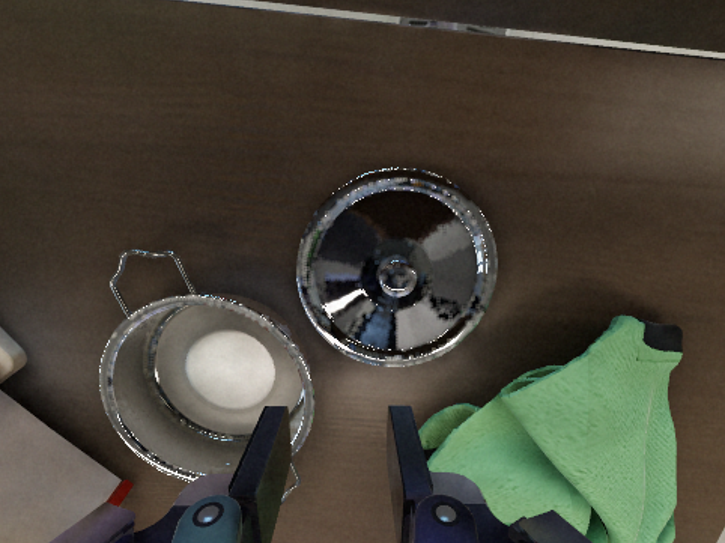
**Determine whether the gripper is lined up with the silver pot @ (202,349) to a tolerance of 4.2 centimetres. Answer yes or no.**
no

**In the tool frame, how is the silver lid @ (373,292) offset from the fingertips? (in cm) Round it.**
1 centimetre to the right, 3 centimetres up, 7 centimetres forward

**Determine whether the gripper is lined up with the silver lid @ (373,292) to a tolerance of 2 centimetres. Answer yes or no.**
no

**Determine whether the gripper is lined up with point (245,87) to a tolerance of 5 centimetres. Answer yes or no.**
no

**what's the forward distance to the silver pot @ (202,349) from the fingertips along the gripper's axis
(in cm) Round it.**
7 centimetres

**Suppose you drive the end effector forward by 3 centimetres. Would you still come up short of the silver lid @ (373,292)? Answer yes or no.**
yes

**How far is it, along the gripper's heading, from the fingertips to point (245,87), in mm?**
73 millimetres

